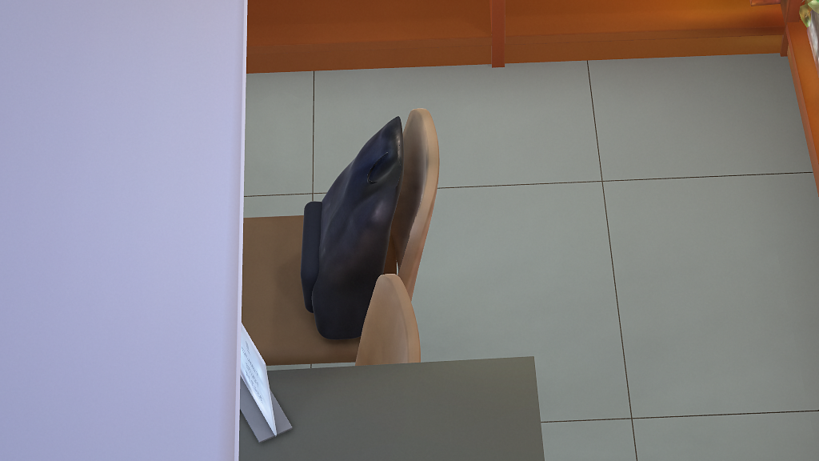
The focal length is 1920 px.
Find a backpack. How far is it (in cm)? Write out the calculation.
Position in the image: (349, 230)
Edges: (323, 336), (364, 145)
Size in the image = √((364 - 323)² + (336 - 145)²) = 195 px
True size ≈ 44.1 cm
Distance = focal length × true size / size in the image = 1920 × 44.1 / 195 = 434.2 cm
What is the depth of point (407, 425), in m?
3.35
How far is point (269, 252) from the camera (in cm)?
453.9
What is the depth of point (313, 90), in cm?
556.7
